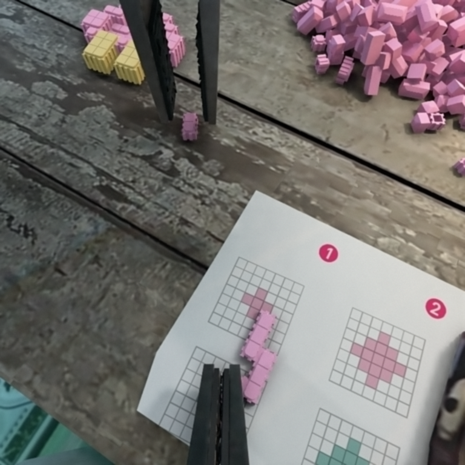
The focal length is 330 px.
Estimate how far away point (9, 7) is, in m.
0.23
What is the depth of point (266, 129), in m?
0.20
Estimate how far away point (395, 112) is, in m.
0.20
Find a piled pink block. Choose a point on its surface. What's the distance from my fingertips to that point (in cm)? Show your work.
Where the fingertips would meet: at (222, 387), depth ≈ 13.3 cm
Piled pink block: at (393, 16), depth ≈ 18.9 cm
Ahead = object depth − fingertip depth = 18.9 − 13.3 = 5.6 cm
Right of the fingertips ≈ 9.5 cm
Down from the fingertips ≈ -18.4 cm
Distance = √(ahead² + right² + down²) = √(5.6² + 9.5² + (-18.4)²) = 21.5 cm
